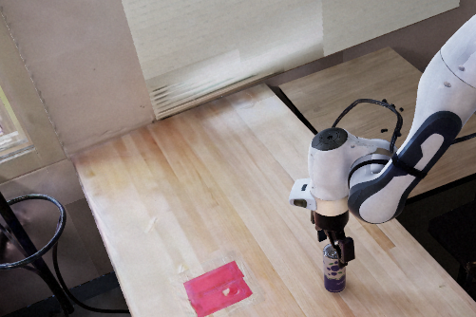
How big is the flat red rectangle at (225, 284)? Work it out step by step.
Physical size ≈ 20.4 cm
Edge pixels: (181, 305), (252, 272)
Apparent size = sqrt((252 - 181)^2 + (305 - 272)^2) = 78 px
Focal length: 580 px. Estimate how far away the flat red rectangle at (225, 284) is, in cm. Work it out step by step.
Distance = focal length * physical size / apparent size = 580 * 20.4 / 78 = 151.7 cm
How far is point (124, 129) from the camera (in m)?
2.035
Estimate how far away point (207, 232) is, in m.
1.644
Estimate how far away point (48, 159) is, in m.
1.989
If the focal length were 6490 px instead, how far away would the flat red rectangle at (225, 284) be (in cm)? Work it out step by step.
Distance = focal length * physical size / apparent size = 6490 * 20.4 / 78 = 1697.4 cm
